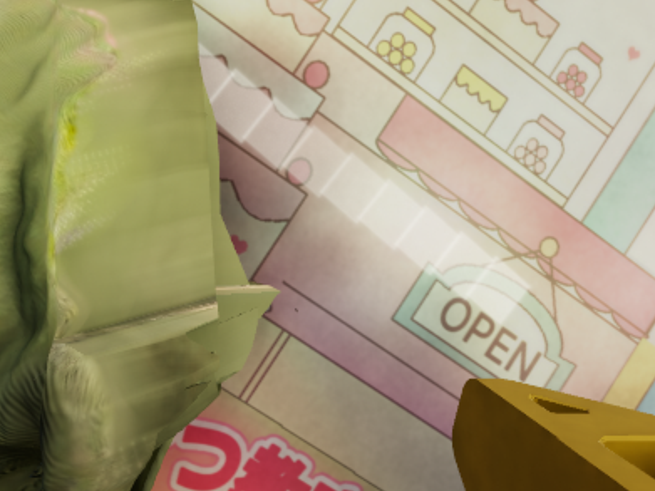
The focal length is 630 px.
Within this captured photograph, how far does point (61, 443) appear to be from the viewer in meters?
0.12

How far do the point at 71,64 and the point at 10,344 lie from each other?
7.1 cm

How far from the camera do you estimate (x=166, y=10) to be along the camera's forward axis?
0.16 meters

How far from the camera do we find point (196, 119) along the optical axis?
0.546 feet

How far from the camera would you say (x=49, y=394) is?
0.12 metres

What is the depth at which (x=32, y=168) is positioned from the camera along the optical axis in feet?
0.44

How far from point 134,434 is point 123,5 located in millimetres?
108

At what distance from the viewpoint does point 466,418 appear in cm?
10.5

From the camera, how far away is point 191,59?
170 millimetres

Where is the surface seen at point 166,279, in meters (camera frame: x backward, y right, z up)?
(-0.151, -0.042, -0.008)

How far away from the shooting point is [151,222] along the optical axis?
154 mm

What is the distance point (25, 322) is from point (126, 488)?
43 millimetres

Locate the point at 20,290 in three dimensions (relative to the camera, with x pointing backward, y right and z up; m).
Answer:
(-0.137, -0.074, -0.011)

